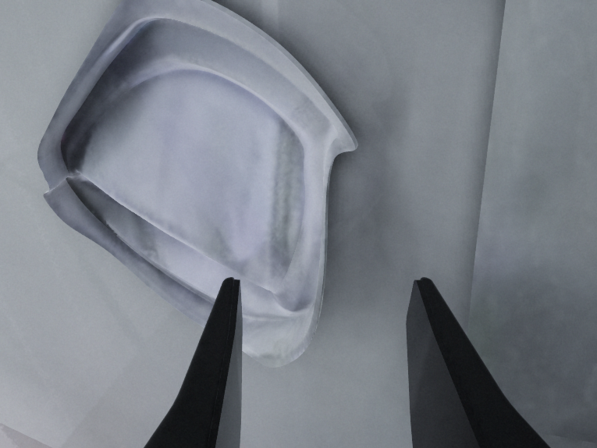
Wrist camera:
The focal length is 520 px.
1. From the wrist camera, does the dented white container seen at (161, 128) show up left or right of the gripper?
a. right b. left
b
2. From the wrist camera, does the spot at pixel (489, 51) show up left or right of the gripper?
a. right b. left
a
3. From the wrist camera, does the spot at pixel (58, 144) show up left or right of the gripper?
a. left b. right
a
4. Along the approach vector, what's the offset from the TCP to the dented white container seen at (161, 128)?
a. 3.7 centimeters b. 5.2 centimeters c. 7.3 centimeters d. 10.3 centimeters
a
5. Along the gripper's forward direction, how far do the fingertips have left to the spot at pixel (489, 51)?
1.9 centimeters
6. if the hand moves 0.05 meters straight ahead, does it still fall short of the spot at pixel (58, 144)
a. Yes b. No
b
